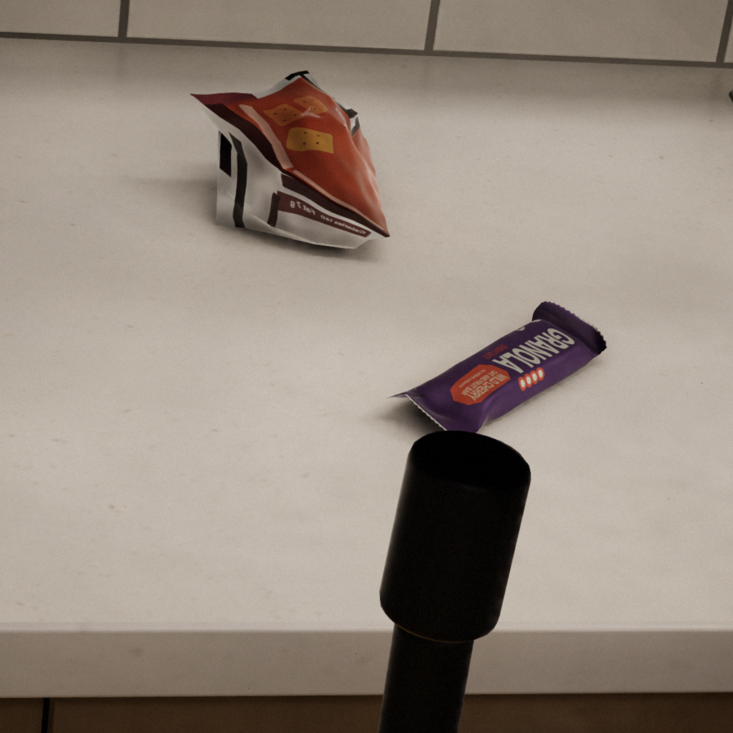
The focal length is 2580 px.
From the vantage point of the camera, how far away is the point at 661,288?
146.1 centimetres

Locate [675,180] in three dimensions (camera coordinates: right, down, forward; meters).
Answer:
(0.190, -0.114, 1.586)

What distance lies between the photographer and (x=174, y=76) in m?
1.629

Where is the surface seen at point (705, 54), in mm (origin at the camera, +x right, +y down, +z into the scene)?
(228, -210, 1739)

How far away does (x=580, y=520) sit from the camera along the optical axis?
1244 millimetres

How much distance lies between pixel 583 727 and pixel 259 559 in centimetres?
18.1

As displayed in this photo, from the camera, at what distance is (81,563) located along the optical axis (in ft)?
3.817

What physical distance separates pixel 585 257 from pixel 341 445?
0.880 ft

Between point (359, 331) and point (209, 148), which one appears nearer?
point (359, 331)

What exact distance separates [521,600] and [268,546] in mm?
119

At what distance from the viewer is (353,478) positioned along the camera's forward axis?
1.251 metres

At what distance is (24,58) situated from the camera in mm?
1625

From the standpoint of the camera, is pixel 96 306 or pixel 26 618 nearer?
pixel 26 618

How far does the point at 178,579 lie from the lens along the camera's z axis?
1162 mm

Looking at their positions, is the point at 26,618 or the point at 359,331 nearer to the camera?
the point at 26,618

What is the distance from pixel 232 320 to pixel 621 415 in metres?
0.212

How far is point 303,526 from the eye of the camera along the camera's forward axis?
1.211 meters
